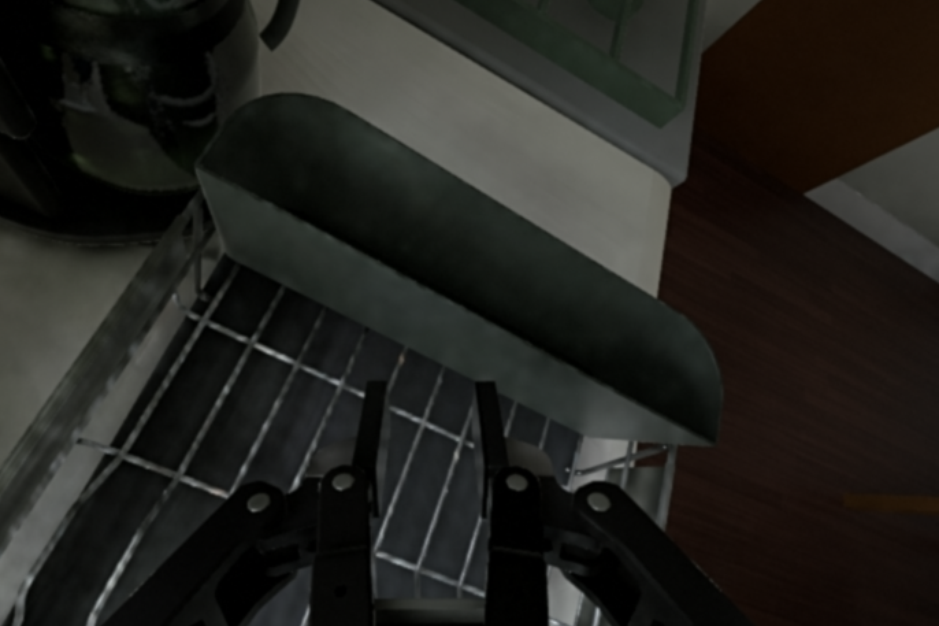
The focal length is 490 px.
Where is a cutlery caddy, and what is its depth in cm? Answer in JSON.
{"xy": [530, 328], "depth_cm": 36.3}
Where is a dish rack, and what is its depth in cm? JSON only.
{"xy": [23, 471], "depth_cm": 21.3}
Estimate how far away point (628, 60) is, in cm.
57.9
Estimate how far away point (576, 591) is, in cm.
39.2
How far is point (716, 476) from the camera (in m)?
1.66
